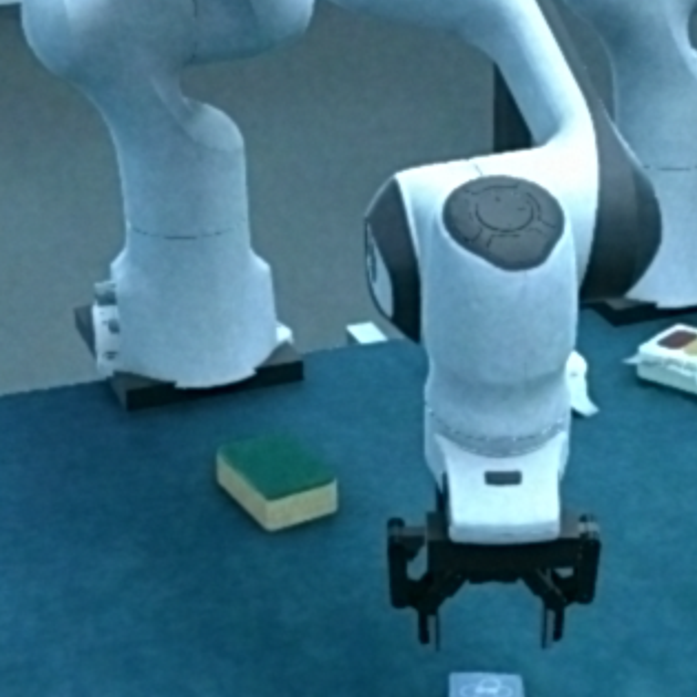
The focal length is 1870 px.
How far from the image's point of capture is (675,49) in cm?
178.4

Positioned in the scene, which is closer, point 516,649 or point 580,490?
point 516,649

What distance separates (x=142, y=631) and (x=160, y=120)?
470 millimetres

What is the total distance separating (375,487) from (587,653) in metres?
0.30

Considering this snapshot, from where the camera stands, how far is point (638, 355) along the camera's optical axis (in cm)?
176.5

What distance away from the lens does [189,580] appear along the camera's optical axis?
146.1cm

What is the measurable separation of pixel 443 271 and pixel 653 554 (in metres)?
0.52

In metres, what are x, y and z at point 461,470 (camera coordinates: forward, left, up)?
(1.088, -0.066, -0.071)

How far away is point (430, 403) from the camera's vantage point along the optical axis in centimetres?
110.6

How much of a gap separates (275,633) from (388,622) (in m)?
0.09

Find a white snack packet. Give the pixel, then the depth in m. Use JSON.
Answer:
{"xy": [669, 355], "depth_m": 1.745}

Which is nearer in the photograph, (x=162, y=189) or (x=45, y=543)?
(x=45, y=543)

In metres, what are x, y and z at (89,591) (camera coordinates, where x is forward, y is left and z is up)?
(1.450, 0.200, -0.188)

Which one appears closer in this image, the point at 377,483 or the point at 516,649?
the point at 516,649

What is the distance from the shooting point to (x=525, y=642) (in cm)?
136.8

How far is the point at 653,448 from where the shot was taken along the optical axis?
1643mm

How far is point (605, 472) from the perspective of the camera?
5.263 ft

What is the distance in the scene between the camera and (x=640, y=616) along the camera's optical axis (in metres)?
1.40
